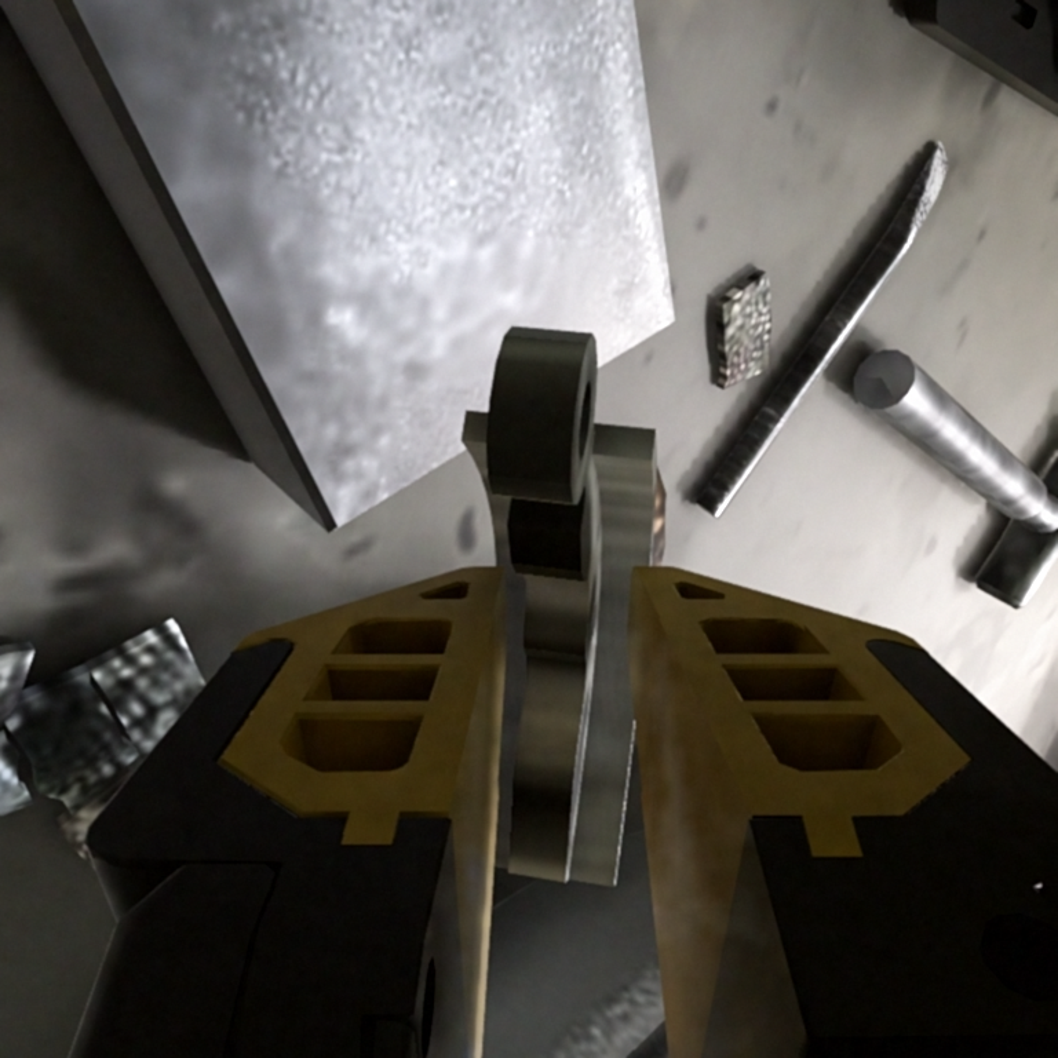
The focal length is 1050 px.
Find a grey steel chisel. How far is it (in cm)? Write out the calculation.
Position in the image: (828, 328)
Endpoints: (708, 513), (946, 161)
Size in the image = √((946 − 708)² + (513 − 161)²) = 425 px
True size ≈ 13.1 cm
Distance from the camera = focal length × true size ÷ size in the image = 1050 × 13.1 ÷ 425 = 32.4 cm
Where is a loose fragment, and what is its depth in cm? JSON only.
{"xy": [65, 747], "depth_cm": 21.8}
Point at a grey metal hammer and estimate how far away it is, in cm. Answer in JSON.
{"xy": [980, 463], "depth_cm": 39.8}
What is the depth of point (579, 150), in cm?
19.3
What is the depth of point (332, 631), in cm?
11.0
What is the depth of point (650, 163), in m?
0.206
